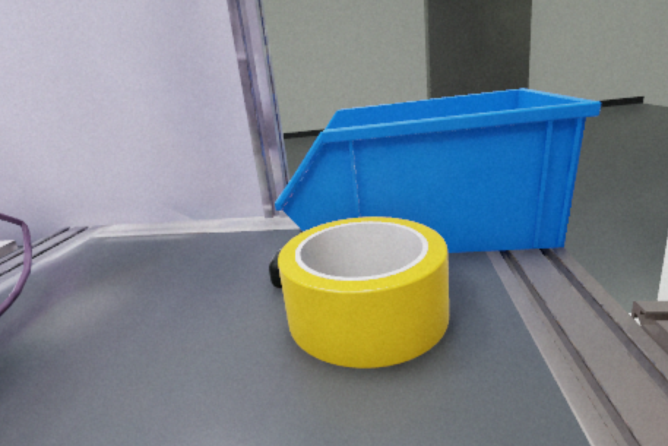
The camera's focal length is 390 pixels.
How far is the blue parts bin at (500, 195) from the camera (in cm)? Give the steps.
Physical span ≈ 21.0 cm
Opposite edges: (291, 179), (577, 166)
Span in the image = √((577 − 291)² + (179 − 166)²) = 286 px
Distance from the camera = focal length × physical span / span in the image = 390 × 21.0 / 286 = 28.6 cm
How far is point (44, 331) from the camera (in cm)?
28.8
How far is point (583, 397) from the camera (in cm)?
17.9
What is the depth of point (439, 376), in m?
0.200
